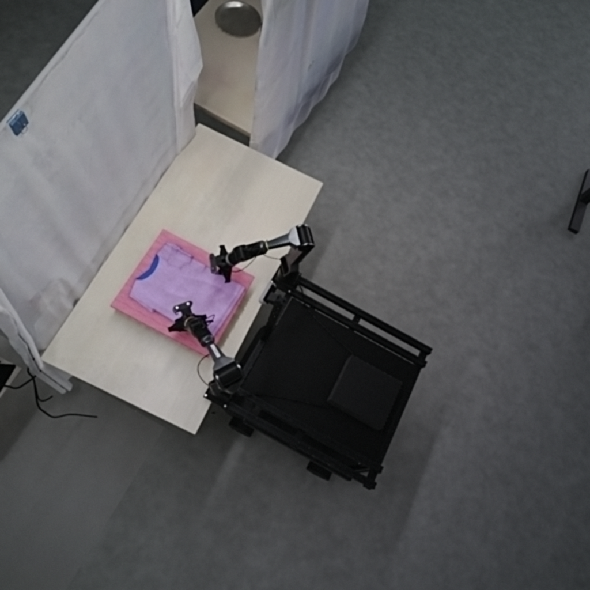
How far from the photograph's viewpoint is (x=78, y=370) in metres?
2.171

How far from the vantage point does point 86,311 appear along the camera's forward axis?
2.264 metres

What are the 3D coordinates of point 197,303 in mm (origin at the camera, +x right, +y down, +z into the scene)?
(-421, 39, 2250)

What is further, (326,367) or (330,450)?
(330,450)

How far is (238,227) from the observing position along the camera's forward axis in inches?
99.60

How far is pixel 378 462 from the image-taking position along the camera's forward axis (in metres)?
2.259

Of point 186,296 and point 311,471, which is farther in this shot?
point 311,471

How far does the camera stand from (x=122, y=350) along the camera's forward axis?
2.231m

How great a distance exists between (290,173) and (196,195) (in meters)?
0.503

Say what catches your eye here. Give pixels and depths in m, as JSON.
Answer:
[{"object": "box", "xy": [358, 385], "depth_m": 2.281}]

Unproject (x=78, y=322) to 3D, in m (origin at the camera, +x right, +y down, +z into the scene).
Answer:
(-0.937, 0.121, 2.240)

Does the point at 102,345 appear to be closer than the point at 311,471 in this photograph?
Yes

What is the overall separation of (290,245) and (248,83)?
1278 mm

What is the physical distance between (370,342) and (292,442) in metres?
0.596

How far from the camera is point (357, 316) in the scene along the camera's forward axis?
8.105 ft

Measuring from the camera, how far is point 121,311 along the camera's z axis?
219.1cm

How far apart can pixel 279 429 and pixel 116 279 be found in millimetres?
985

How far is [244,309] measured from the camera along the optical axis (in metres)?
2.388
